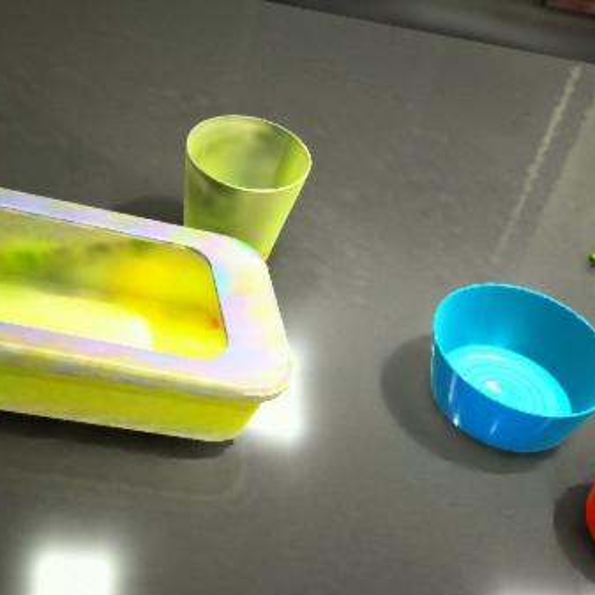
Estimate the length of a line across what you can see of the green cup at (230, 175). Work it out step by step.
Actual size ≈ 7.4 cm
Edge pixels: (185, 156), (294, 202)
Size in the image = √((294 - 185)² + (202 - 156)²) = 118 px
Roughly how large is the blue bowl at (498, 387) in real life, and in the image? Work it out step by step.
Actual size ≈ 11.9 cm
Edge pixels: (446, 298), (577, 428)
Size in the image = √((577 - 446)² + (428 - 298)²) = 185 px
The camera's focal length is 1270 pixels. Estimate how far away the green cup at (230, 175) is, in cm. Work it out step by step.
Depth = focal length · actual size / size in the image = 1270 · 7.4 / 118 = 79.6 cm
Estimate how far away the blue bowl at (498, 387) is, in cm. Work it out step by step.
Depth = focal length · actual size / size in the image = 1270 · 11.9 / 185 = 81.7 cm
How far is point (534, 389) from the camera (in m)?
0.830
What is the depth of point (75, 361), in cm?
66.6
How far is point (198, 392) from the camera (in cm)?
68.5
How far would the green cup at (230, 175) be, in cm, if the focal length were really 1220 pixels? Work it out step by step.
Depth = focal length · actual size / size in the image = 1220 · 7.4 / 118 = 76.5 cm
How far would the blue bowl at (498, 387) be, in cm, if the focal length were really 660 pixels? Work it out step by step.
Depth = focal length · actual size / size in the image = 660 · 11.9 / 185 = 42.5 cm
